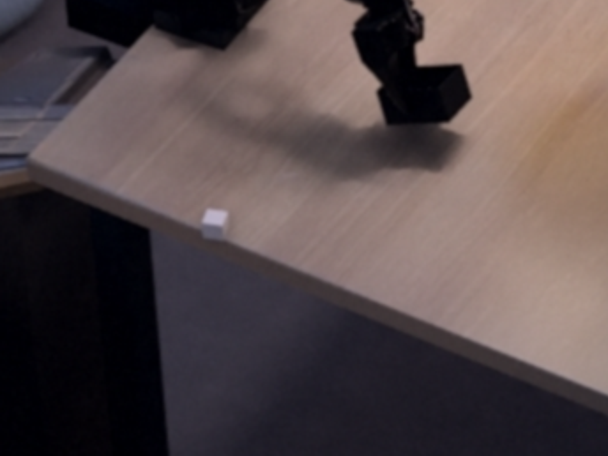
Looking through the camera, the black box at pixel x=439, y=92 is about 3.92 m away.
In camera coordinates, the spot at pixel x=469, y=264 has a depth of 3.85 m.
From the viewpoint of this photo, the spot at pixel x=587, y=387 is 3.73 m away.
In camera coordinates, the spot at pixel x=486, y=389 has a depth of 4.80 m.
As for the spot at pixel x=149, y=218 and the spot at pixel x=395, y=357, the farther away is the spot at pixel x=395, y=357.
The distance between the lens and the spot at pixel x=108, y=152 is 3.99 m.
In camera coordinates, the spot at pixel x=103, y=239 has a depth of 4.06 m.
